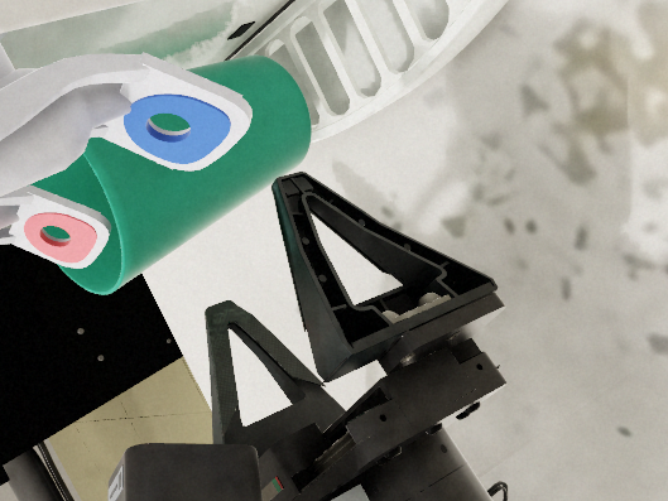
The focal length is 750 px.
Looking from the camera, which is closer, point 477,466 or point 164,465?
point 164,465

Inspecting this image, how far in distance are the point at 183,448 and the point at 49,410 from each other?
46.34 inches

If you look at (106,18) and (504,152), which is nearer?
(106,18)

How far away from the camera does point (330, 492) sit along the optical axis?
0.814 ft

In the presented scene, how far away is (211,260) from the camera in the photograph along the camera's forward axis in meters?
0.494

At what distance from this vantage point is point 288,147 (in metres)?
0.332

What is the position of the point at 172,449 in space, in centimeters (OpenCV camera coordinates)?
(-4.8, 5.9, 21.5)

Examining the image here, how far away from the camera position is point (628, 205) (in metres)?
0.286

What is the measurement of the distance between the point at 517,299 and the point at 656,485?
0.320ft

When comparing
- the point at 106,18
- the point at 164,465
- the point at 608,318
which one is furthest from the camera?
the point at 608,318

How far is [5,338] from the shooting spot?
1.259 meters

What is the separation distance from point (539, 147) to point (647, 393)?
4.31 inches

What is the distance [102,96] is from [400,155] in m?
0.187

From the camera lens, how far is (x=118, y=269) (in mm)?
311

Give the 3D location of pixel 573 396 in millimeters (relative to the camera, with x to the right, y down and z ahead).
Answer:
(106, 65, 337)

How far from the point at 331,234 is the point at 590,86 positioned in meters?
0.163

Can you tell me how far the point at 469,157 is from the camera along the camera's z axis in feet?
1.066

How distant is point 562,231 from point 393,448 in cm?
12.8

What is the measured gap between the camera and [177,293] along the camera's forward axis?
1.782 ft

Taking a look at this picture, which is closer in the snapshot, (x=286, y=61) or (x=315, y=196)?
(x=315, y=196)

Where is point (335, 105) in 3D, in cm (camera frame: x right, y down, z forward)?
(0.0, -6.8, 35.6)

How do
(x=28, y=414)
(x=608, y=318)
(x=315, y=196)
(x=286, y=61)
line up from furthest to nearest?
1. (x=28, y=414)
2. (x=286, y=61)
3. (x=608, y=318)
4. (x=315, y=196)

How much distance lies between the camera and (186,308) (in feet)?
1.782
